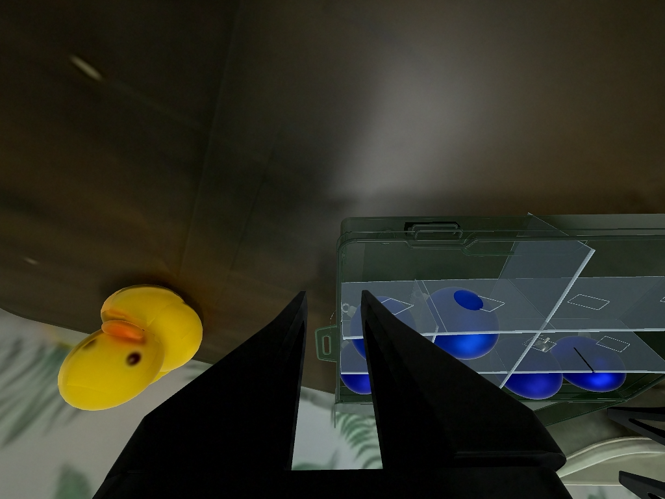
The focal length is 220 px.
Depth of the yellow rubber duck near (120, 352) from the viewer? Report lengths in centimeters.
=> 15.4
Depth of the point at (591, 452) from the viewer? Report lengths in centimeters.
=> 26.9
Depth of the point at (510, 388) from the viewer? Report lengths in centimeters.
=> 21.5
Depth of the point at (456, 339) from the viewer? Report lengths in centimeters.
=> 16.0
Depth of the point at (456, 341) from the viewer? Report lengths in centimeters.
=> 16.0
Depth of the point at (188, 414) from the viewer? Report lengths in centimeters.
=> 4.1
